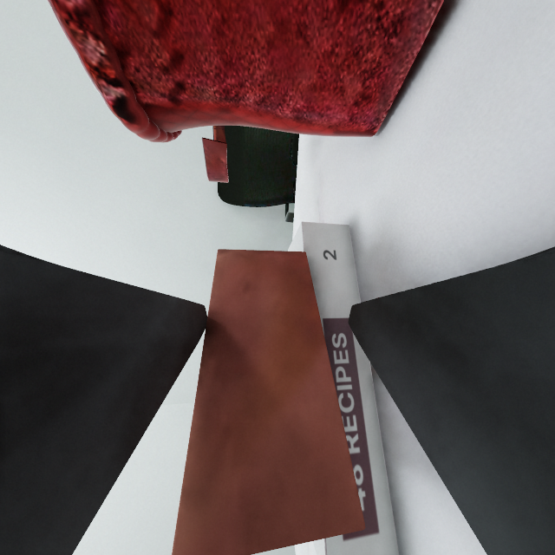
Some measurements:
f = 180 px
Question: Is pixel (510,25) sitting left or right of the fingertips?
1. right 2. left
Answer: 1

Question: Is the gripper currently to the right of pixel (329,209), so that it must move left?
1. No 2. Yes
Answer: 1

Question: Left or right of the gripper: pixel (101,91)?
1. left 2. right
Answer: 1

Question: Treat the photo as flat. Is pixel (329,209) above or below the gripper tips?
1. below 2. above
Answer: 2

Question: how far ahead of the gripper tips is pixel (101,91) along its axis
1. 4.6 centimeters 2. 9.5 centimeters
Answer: 1

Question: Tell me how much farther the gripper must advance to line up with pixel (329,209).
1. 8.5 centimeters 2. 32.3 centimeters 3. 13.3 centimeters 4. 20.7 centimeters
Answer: 3

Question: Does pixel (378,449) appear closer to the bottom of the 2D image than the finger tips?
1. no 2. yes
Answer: 2

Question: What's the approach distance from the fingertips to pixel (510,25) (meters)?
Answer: 0.015 meters

